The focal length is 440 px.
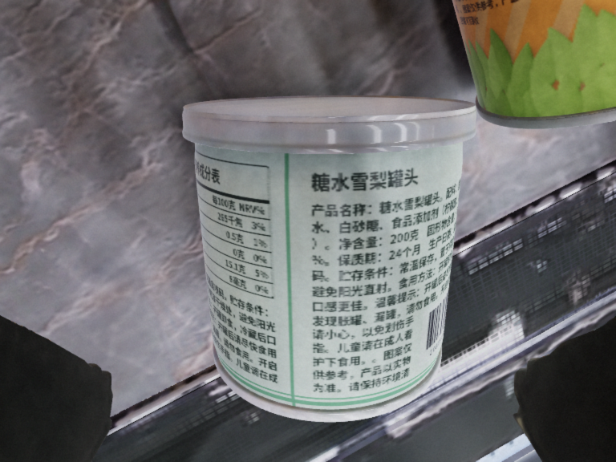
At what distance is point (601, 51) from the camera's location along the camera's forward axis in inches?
3.63

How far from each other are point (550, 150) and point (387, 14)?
0.087 meters

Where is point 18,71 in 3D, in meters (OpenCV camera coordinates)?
(-0.078, -0.043, 0.117)

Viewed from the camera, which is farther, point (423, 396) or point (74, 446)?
point (423, 396)

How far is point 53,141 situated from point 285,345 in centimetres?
8.9

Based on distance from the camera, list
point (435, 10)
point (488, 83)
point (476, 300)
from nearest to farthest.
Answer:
point (488, 83)
point (435, 10)
point (476, 300)

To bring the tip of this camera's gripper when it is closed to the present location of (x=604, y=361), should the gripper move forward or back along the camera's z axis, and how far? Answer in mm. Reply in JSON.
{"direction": "back", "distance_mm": 25}

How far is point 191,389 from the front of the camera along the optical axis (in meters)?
0.158

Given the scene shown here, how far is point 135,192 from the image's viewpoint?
0.442 ft

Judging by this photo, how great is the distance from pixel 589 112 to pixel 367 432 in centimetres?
15.0

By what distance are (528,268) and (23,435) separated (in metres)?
0.180

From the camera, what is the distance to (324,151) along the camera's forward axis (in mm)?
76

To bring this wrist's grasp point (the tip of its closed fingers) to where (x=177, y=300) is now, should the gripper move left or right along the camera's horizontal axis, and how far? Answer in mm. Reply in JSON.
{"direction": "left", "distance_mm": 46}

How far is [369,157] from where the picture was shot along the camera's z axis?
0.262 ft

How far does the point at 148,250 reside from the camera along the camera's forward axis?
5.58 inches

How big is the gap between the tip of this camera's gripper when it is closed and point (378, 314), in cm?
1.6

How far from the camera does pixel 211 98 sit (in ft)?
0.433

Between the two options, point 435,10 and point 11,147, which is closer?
point 11,147

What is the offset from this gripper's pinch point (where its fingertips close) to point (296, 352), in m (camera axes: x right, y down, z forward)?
(-0.004, 0.000, 0.004)

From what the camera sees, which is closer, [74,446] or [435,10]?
[74,446]

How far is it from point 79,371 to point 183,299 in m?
0.070

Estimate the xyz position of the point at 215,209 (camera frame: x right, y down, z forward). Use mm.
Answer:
(-20, -5, 94)

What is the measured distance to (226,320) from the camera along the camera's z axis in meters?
0.103

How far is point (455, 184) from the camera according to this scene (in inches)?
3.74

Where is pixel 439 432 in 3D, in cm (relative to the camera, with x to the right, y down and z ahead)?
(6.0, 9.1, 19.7)

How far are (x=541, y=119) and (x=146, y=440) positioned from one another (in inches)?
6.49

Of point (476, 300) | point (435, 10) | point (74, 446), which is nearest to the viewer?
point (74, 446)
